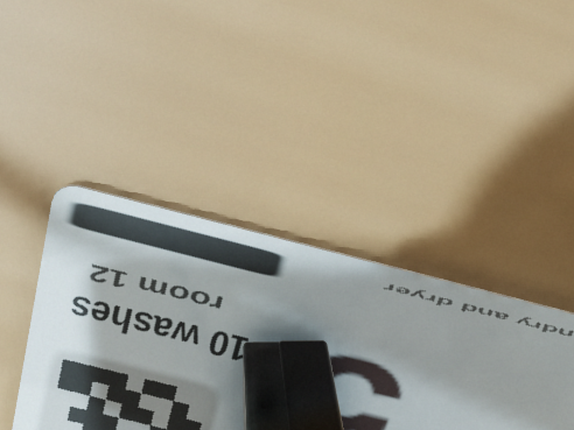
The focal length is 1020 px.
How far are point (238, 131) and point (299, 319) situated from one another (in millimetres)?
29

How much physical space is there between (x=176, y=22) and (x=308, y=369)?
5.0 cm

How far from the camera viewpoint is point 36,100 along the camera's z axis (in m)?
0.136

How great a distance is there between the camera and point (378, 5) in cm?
13.5

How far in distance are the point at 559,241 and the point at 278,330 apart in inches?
1.67

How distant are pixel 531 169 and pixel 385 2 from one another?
0.032 m

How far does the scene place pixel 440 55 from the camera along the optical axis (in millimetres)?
138

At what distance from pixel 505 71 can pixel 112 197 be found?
0.056 metres

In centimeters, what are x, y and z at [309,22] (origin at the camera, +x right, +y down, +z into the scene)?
(0.3, -2.6, 13.5)

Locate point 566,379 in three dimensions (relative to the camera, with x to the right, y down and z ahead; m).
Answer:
(0.041, 0.024, 0.154)

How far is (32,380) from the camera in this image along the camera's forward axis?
148mm

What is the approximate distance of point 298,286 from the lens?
0.477ft

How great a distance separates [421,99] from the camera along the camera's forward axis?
0.459 ft

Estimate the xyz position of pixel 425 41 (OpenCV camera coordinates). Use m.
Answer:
(0.018, -0.023, 0.137)

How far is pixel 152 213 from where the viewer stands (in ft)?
0.460

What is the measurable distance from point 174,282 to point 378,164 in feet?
0.109

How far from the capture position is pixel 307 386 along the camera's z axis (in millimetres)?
134

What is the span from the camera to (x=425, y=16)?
136mm
